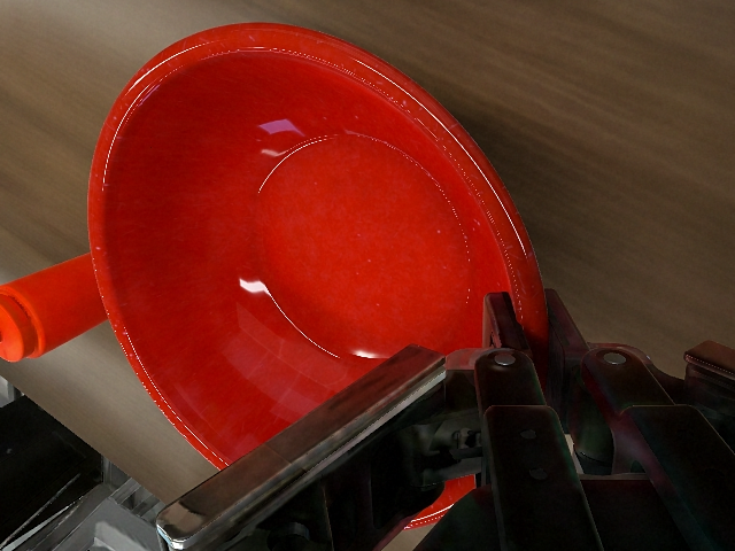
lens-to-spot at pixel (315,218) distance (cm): 22.2
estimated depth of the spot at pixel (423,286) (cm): 21.0
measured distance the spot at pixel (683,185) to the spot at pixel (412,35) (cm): 10.7
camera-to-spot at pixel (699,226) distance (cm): 19.7
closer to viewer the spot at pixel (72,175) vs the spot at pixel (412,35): spot at pixel (412,35)
